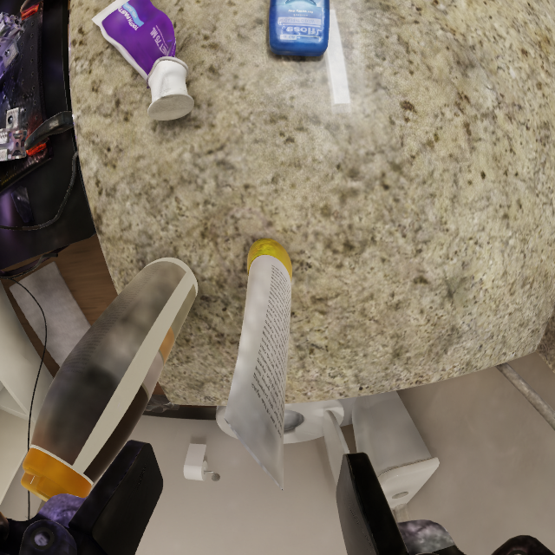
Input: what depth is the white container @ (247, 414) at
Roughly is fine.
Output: approx. 8 cm
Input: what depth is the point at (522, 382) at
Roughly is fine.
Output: approx. 26 cm
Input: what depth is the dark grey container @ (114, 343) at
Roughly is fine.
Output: approx. 12 cm
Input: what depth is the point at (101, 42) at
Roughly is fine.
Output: approx. 13 cm
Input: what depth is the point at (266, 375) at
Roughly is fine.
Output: approx. 10 cm
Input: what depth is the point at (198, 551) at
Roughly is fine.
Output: approx. 77 cm
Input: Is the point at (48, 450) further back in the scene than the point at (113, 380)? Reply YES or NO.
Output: NO
